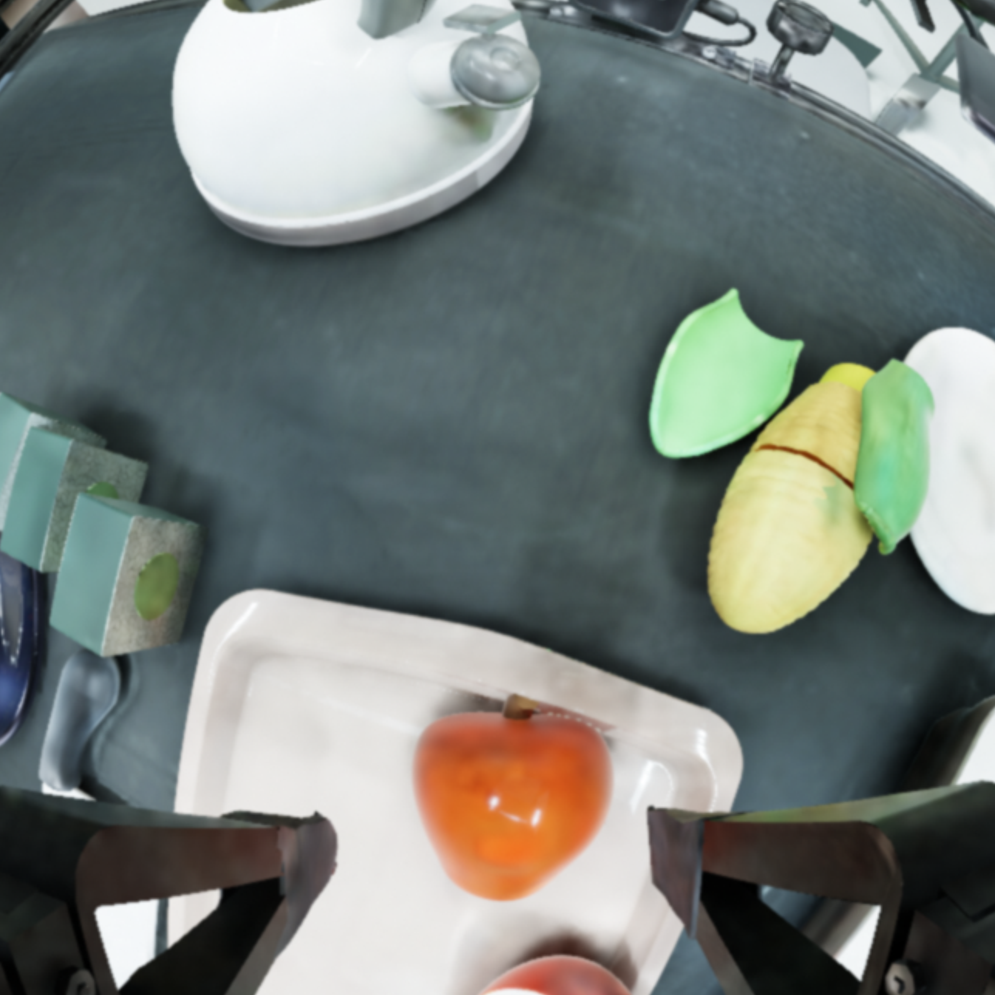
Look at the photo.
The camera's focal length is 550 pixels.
**Sideways and up-down adjustment to point the claw at the white toy cleaver near (99, 680), in centimetres? Round it.**
Left by 12 cm, up by 2 cm

**In the end effector's frame, what is the left/right and up/down move toward the spot at pixel (470, 274), in centimetres? Round it.**
Left by 1 cm, up by 14 cm

**How much approach distance remains between the fingertips and the white toy cleaver near (99, 680), in centimetres? Round it.**
About 2 cm

**what in-plane offset gets the end effector aligned with the spot at pixel (845, 720) in the wrist cam view
Measure in centimetres. Round it.**
Right by 11 cm, up by 1 cm

